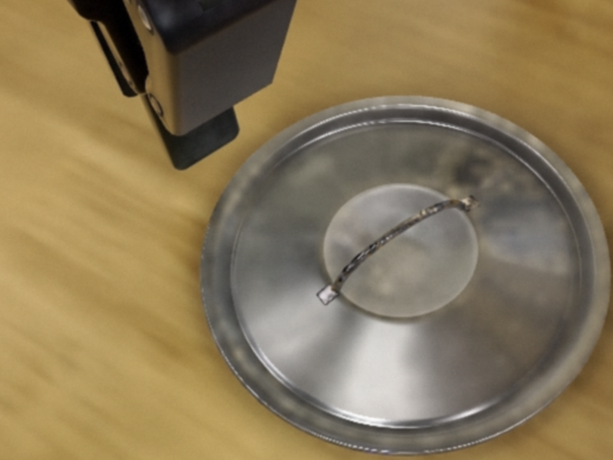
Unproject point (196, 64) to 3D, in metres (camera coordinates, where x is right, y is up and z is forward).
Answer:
(-0.020, 0.029, 0.155)

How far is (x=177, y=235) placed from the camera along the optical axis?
27.8 centimetres

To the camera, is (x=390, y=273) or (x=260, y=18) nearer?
(x=260, y=18)

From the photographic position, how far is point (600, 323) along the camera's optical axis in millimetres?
243

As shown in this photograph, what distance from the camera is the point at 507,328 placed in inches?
9.66

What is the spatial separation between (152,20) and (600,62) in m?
0.203

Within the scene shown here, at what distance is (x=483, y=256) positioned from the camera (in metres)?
0.253

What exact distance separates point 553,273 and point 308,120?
0.306ft

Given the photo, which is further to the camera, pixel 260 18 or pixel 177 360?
pixel 177 360

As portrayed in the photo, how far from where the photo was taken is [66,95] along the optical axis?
31.5 cm

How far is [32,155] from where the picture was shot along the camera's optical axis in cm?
30.1

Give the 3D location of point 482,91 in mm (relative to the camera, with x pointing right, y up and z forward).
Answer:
(60, 47, 298)

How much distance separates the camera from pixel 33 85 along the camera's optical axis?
0.319 m

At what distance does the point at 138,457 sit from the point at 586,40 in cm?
20.4

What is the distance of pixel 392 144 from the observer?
28.3 centimetres

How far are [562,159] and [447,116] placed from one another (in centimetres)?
4.0
